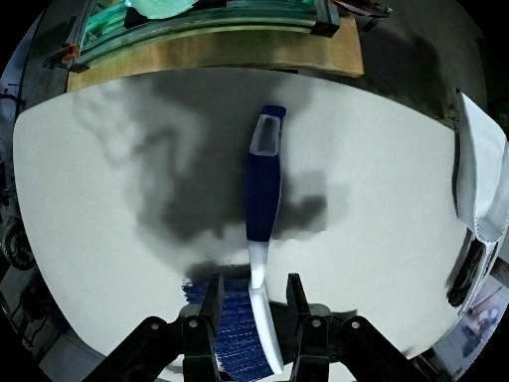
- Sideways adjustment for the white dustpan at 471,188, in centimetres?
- Approximately 25.1cm right.
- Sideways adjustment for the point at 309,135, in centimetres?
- Approximately 4.4cm right.
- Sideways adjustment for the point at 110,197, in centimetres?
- Approximately 14.7cm left.
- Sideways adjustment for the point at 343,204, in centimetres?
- Approximately 7.9cm right.
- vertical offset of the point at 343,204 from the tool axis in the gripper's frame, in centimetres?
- Move 3.9cm up.
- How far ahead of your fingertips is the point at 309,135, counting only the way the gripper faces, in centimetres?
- About 5.1cm.
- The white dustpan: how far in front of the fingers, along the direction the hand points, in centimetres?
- Roughly 1.4cm.
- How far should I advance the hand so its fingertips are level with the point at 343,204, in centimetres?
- 5.0cm or so.
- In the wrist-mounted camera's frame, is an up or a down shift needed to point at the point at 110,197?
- The gripper should go up.
